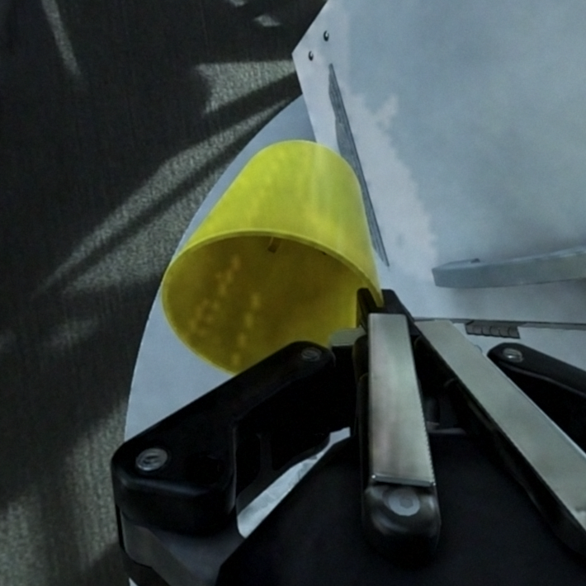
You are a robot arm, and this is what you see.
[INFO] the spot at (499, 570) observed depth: 7.0cm
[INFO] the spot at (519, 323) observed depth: 28.8cm
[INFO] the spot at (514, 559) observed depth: 7.1cm
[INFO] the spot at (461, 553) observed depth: 7.2cm
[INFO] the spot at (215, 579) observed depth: 7.6cm
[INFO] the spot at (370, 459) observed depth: 7.6cm
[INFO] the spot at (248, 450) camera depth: 10.9cm
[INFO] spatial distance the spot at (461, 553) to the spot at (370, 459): 1.8cm
